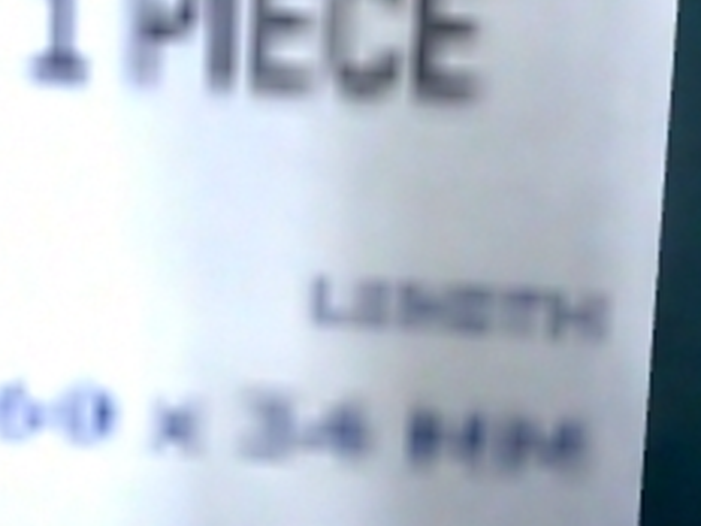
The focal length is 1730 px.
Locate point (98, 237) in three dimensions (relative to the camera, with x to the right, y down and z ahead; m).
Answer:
(-0.013, -0.001, 0.090)

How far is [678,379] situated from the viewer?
0.474 ft

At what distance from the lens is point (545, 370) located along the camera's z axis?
88 mm

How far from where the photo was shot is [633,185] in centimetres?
8.7

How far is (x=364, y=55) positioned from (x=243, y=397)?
0.019m

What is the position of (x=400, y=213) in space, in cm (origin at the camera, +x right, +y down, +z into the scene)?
(0.3, -0.3, 8.8)

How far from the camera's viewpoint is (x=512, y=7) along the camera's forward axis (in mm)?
87

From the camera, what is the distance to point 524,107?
0.286ft

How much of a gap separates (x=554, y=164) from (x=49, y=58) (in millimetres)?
26

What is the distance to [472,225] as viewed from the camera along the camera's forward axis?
0.088 metres

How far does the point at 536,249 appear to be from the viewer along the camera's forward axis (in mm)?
88

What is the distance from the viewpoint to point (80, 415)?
9.1 centimetres
